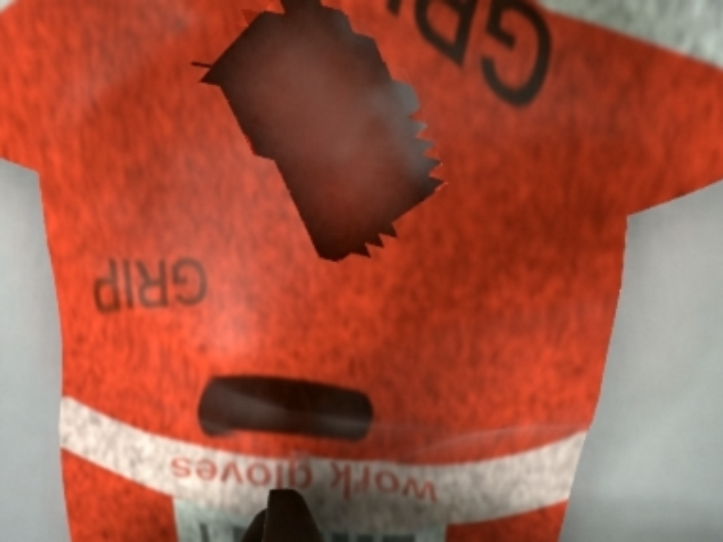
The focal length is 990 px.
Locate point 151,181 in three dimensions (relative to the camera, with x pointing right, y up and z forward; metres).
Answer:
(-0.017, 0.007, 0.081)

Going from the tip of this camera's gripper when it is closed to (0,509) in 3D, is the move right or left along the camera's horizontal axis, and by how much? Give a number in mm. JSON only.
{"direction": "left", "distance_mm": 31}

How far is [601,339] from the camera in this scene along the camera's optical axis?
3.34 inches

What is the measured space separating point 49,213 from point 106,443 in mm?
30

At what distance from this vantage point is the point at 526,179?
7.4cm

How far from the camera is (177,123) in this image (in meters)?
0.08

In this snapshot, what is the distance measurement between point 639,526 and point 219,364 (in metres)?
0.06

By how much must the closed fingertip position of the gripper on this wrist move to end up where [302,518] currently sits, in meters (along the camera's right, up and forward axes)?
(0.003, 0.006, -0.014)

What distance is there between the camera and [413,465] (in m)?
0.10

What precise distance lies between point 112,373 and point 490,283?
0.04 m

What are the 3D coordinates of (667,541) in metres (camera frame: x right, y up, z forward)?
(0.035, -0.031, 0.115)

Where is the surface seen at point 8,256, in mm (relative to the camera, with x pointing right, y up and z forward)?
(-34, 1, 94)

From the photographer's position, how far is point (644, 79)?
6.7 cm

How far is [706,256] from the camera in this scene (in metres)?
0.10

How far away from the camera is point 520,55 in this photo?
0.07 m

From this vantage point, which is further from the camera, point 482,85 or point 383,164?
point 383,164

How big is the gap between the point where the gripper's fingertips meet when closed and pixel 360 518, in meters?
0.009

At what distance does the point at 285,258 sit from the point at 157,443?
0.03m

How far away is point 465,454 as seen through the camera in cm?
10.0

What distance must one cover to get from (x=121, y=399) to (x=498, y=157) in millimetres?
47

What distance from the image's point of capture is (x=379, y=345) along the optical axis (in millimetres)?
85

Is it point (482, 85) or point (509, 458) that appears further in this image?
point (509, 458)

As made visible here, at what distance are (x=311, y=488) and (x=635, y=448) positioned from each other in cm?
3.6

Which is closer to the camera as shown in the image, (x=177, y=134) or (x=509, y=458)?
(x=177, y=134)
